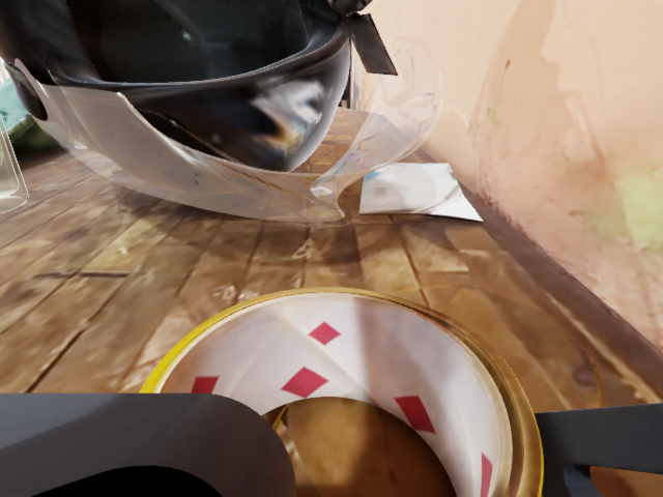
### Give me the range from the camera to the point at (467, 275). (Unit: millimetres) Reply in plain English.
229 mm or so.

### Where along the depth axis is the white paper sheet at (438, 195), counting from the camera, in millimetres? Reply in plain English.
About 356 mm from the camera.

### What's the distance from my viewpoint to the yellow tape roll at (498, 448), in millimetres? Reply in plain English.
Roughly 78 mm.

### Say the depth of the point at (646, 481). (Unit: millimetres) Reply in plain English.
Somewhere near 118 mm.

### the point at (572, 283) further from lens than the point at (635, 457)
True or false?
true

### Is the point at (614, 402) nearer the camera than the point at (97, 23) is? True or false?
true

